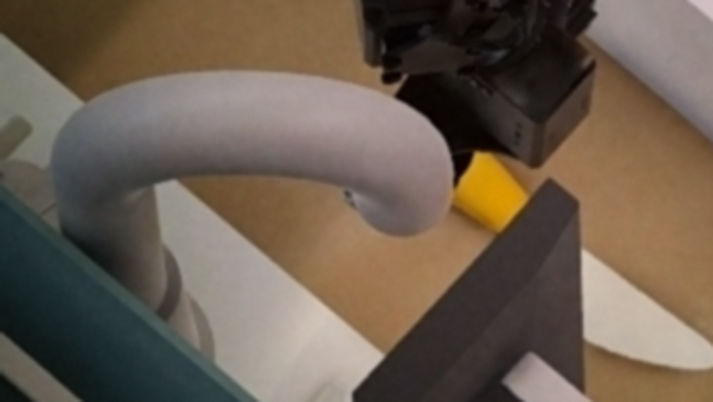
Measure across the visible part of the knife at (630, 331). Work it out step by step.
Real span ≈ 2.0 cm
Edge pixels: (615, 352), (653, 301)
Span in the image = √((653 - 615)² + (352 - 301)²) = 64 px
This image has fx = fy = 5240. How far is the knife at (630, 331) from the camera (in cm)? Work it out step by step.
Distance from the camera = focal length × real span / span in the image = 5240 × 2.0 / 64 = 163.8 cm
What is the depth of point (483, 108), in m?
1.516
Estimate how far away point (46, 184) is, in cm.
148.6
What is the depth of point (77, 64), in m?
1.659
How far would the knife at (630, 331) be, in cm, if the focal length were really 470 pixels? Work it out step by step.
Distance from the camera = focal length × real span / span in the image = 470 × 2.0 / 64 = 14.7 cm
